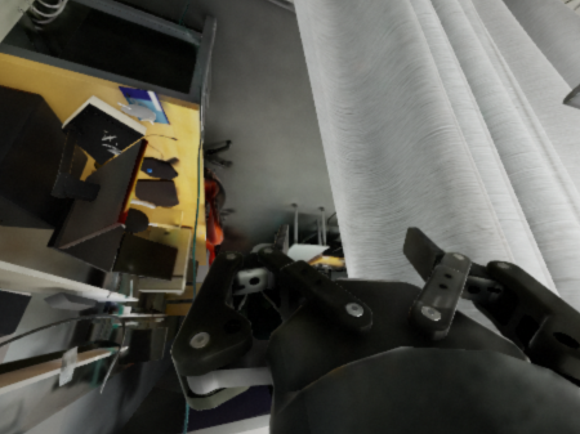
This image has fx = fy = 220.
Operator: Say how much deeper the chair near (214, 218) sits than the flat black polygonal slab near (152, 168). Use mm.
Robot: 479 mm
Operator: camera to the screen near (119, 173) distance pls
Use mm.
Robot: 936 mm
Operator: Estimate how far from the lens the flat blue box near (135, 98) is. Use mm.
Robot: 1020 mm
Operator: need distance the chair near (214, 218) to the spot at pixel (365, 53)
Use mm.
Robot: 1761 mm
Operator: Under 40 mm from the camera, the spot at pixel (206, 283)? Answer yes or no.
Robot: no
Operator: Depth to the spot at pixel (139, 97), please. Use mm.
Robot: 1014 mm
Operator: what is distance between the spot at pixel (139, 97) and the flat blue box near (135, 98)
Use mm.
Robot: 21 mm
